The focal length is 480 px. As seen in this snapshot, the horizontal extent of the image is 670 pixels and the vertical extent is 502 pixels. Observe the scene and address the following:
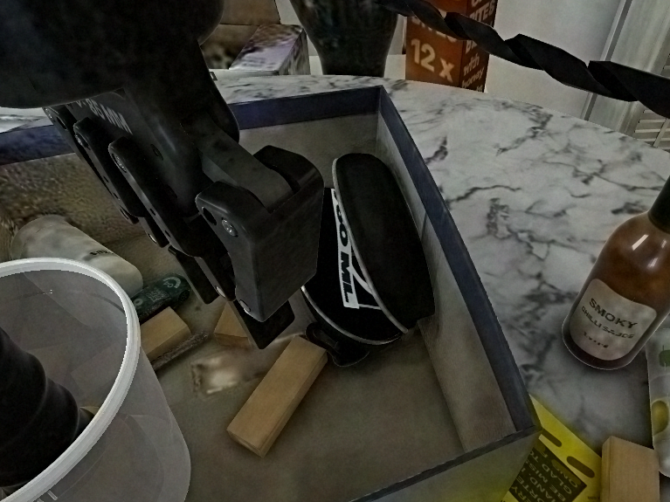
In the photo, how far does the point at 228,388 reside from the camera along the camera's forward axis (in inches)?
12.83

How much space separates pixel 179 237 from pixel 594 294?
0.830 feet

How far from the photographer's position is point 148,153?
13.8 cm

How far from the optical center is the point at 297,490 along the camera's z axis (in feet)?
0.92

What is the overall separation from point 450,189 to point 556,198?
9.8 cm

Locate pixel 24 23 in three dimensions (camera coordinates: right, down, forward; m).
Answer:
(-0.064, -0.047, 0.101)

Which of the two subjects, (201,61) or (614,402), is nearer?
(201,61)

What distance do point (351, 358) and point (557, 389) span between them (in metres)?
0.14

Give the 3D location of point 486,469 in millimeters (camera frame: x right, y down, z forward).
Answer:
(61, 87, 192)

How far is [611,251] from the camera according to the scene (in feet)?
0.90

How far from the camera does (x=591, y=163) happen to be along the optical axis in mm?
478

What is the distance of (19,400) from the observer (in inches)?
7.03

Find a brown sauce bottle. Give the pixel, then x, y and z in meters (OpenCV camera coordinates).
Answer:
[617,284], at (0.162, 0.019, 0.273)

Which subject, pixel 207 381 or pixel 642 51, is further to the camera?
pixel 642 51

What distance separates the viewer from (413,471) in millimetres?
283

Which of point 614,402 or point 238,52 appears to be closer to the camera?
point 614,402

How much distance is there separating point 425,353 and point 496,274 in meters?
0.10

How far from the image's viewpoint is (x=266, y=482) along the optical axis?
28.3 cm
